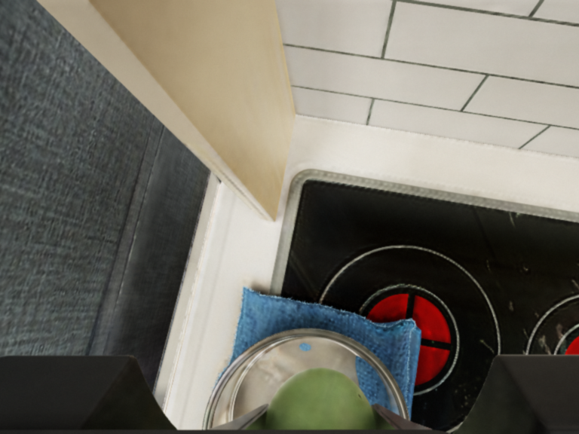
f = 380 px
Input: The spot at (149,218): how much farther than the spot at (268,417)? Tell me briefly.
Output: Just about 213 mm.
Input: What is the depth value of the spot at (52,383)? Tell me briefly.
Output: 48 mm from the camera.
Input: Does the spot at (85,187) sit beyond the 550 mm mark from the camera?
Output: no
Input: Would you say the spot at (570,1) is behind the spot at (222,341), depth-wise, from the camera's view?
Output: no
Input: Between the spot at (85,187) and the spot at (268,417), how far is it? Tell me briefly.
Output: Approximately 195 mm.
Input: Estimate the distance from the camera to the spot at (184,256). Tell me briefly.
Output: I'd say 436 mm.
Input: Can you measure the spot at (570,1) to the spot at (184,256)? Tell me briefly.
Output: ~395 mm
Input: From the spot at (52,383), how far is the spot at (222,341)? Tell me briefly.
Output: Around 193 mm, point to point.
